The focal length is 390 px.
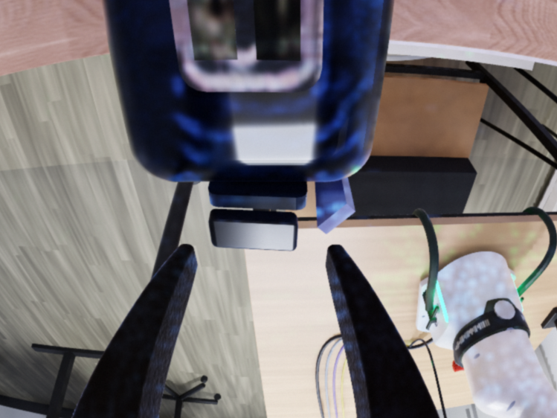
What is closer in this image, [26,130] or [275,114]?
[275,114]

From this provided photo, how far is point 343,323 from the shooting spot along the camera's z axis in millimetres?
121

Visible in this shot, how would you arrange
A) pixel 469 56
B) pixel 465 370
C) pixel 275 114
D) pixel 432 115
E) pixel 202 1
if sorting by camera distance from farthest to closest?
pixel 432 115, pixel 465 370, pixel 469 56, pixel 275 114, pixel 202 1

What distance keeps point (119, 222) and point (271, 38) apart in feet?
5.545

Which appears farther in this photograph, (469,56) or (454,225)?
(454,225)

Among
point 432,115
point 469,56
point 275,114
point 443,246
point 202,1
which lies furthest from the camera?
point 432,115

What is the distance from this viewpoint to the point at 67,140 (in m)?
1.354

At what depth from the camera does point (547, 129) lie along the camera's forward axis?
1.242 m

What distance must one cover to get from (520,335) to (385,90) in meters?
0.809

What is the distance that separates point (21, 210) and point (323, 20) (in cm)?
192.2

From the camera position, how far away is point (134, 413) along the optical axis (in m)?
0.087

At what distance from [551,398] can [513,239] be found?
0.270 metres

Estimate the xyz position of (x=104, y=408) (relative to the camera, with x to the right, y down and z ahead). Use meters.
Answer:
(-0.045, 0.051, 0.086)

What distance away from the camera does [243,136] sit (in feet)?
0.420

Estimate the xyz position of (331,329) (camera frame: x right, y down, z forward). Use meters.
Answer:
(0.100, 0.228, 0.716)

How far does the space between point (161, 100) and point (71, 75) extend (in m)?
1.328

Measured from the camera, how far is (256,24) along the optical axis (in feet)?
0.335

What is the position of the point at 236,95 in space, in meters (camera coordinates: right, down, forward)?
(-0.013, -0.035, 0.118)

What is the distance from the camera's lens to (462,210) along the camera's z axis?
4.186 feet

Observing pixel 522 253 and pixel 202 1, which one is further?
pixel 522 253

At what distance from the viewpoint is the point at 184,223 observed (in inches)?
64.95

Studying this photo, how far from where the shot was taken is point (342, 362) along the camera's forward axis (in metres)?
0.806

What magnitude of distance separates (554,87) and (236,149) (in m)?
1.562
